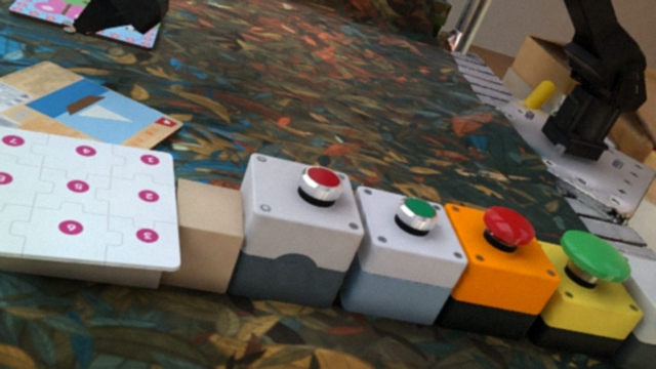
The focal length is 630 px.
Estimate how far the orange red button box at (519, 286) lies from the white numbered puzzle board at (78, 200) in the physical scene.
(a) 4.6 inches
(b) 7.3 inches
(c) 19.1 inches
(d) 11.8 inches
d

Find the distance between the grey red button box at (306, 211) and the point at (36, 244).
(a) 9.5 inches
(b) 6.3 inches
b

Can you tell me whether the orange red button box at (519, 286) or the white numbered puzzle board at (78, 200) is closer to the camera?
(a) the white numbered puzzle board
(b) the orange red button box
a

